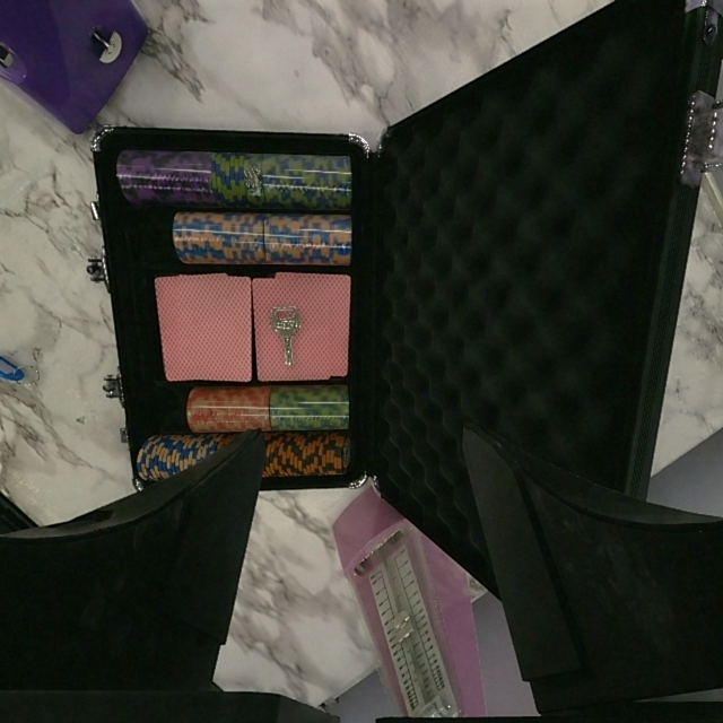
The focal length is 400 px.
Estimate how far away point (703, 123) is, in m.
0.138
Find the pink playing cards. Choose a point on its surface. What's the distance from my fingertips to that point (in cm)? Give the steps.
Where the fingertips would meet: pixel (363, 420), depth ≈ 14.3 cm
Pink playing cards: pixel (228, 354), depth ≈ 34.0 cm
Forward = object depth - fingertip depth = 34.0 - 14.3 = 19.7 cm
Right of the fingertips ≈ -11.4 cm
Down from the fingertips ≈ -2.7 cm
Distance = √(forward² + right² + down²) = √(19.7² + (-11.4)² + (-2.7)²) = 22.9 cm
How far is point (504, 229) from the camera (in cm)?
22.1
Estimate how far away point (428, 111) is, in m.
0.251
